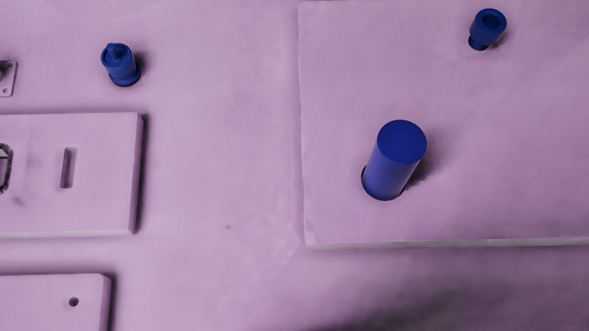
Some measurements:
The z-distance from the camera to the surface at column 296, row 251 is 20.7 centimeters.
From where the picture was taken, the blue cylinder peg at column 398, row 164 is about 16.7 centimeters away.
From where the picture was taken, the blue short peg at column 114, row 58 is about 22.0 centimeters away.
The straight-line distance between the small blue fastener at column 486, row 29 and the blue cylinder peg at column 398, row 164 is 8.0 centimeters.
